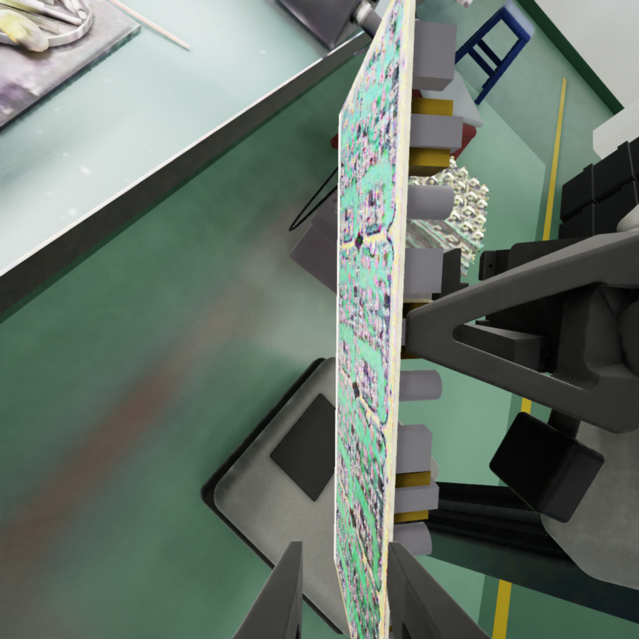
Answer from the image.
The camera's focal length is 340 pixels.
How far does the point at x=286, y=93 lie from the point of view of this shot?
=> approximately 31.8 centimeters
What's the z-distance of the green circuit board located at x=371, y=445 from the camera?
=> approximately 14.1 centimeters
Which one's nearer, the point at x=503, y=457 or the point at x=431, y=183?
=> the point at x=503, y=457
